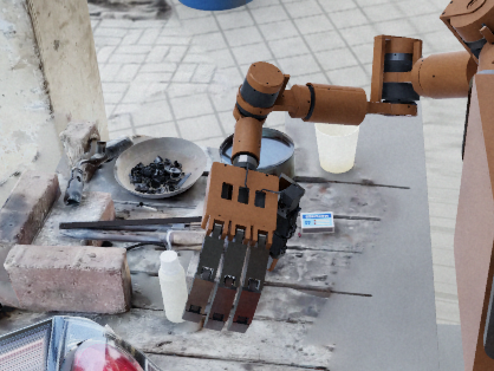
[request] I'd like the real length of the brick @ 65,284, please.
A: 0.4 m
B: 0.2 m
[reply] B
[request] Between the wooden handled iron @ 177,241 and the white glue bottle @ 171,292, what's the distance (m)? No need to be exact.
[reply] 0.1 m
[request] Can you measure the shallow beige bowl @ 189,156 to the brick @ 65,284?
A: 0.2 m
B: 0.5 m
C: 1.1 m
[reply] B
